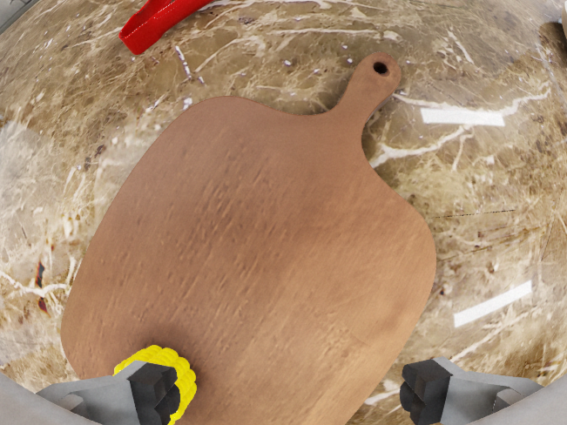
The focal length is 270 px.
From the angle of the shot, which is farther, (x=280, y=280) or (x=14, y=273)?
(x=14, y=273)

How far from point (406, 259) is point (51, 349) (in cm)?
30.5

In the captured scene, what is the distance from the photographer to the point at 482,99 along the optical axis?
0.566 feet

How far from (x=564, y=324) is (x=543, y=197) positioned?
0.14 meters

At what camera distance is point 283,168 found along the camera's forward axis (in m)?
0.15

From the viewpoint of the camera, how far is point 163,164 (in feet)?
0.51

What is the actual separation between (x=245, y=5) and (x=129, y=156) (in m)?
0.16

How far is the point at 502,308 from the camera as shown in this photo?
0.506ft

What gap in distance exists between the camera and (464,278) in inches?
6.25

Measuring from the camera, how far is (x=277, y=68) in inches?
7.07

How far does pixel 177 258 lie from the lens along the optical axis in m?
0.15

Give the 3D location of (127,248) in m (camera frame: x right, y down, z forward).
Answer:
(-0.099, 0.023, 0.152)

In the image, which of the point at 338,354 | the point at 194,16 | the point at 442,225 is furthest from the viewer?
the point at 194,16

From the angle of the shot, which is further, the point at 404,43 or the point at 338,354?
the point at 404,43

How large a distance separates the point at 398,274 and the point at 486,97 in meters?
0.18

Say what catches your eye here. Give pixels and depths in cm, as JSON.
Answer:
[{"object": "brown cutting board", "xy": [322, 252], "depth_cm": 14.8}]

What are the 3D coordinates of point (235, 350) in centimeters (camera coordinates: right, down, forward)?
(-2.8, 8.1, 14.3)

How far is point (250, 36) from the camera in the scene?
0.18m
